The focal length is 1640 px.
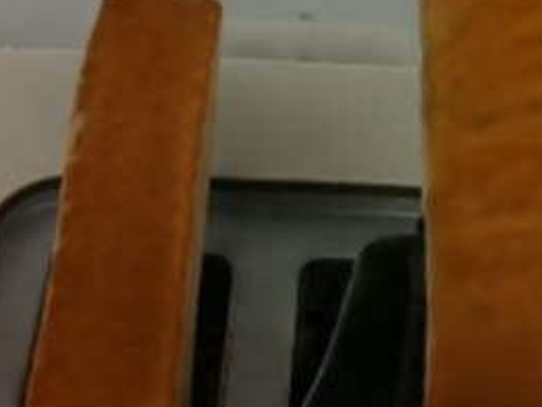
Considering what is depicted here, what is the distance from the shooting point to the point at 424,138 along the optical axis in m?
0.11

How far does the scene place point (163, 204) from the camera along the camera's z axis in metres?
0.21

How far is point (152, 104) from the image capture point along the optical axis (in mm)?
224

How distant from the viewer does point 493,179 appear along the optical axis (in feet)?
0.33

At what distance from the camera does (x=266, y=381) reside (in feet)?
0.86

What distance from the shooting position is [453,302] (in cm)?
9.5

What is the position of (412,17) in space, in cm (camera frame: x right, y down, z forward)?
(4.3, -5.6, 49.4)

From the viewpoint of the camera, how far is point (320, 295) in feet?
0.96

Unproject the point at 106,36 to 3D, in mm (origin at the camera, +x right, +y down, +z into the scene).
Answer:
(-23, -24, 235)

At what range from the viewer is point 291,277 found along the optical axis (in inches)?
10.90

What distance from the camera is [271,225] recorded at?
0.937ft

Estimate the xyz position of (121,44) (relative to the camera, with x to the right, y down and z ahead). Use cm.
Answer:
(-2.1, -2.2, 23.3)
